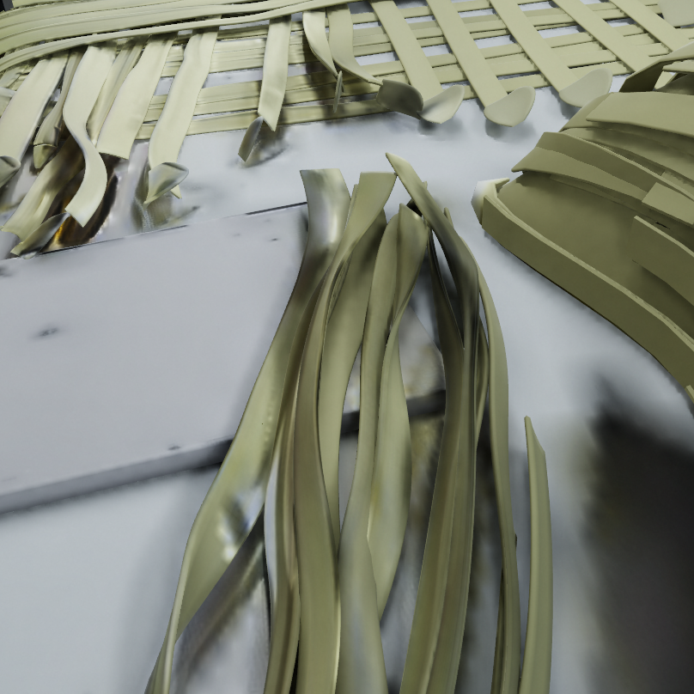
does the camera sit more than 790 millimeters from the olive-yellow strip at (465, 478)
[A] Yes [B] No
[B] No
Is the point at (62, 273) nearer the camera than the palm leaf strip at (495, 331), or is it the reverse?
[A] the point at (62, 273) [B] the palm leaf strip at (495, 331)
[B] the palm leaf strip at (495, 331)
I want the one farther from the camera, the point at (249, 405) or the point at (625, 235).
[A] the point at (249, 405) [B] the point at (625, 235)
[B] the point at (625, 235)
